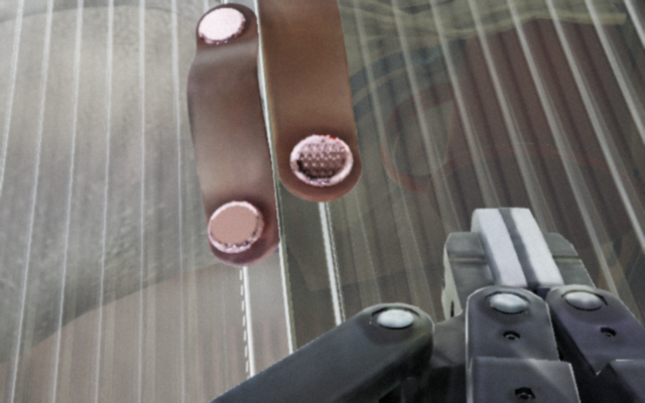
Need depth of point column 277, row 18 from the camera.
19.7 centimetres

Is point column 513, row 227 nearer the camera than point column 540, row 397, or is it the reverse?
point column 540, row 397

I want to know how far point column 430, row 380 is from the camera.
11.4 centimetres

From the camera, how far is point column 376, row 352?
10.8 centimetres

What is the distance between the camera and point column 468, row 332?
11.4 centimetres

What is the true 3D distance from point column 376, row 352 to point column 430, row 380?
1.2 centimetres

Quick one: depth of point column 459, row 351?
11.8 centimetres

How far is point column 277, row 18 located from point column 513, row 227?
8.5 centimetres

